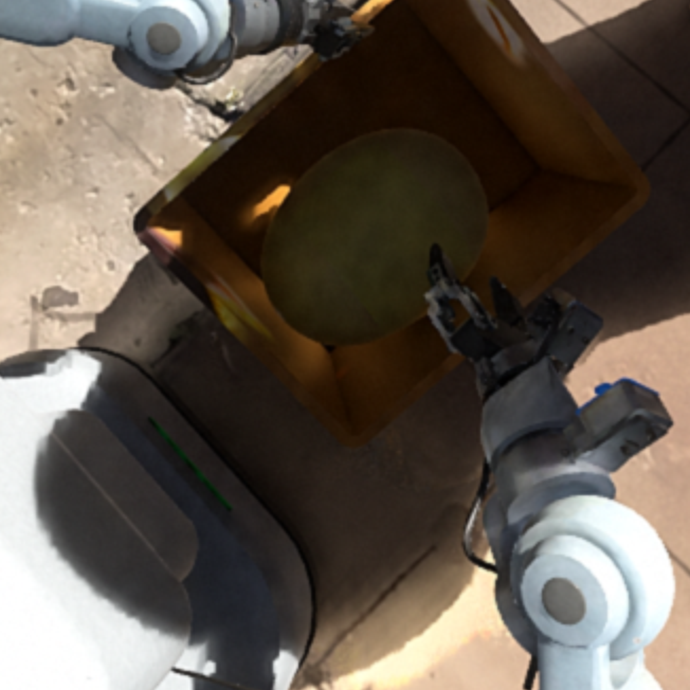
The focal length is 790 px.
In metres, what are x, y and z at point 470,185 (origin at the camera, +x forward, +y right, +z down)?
(0.985, 0.158, -0.203)

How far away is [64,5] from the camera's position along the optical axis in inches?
21.75

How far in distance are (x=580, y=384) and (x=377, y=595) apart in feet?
1.414

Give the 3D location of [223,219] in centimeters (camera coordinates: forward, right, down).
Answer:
(114.1, -17.9, -18.7)

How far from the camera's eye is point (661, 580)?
49.6 centimetres

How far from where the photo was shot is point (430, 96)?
1.124m

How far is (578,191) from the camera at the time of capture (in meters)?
1.035

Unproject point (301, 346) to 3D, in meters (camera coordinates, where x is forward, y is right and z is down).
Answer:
(1.095, -0.060, -0.002)

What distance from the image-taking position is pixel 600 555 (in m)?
0.491

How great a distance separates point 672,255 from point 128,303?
842 millimetres

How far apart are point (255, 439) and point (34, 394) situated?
358 millimetres

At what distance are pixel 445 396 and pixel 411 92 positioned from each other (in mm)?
455

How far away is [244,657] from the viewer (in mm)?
983

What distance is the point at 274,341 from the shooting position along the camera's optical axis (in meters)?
0.979

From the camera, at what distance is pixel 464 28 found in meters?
0.970

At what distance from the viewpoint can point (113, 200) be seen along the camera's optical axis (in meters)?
1.276

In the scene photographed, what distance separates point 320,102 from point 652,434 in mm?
746
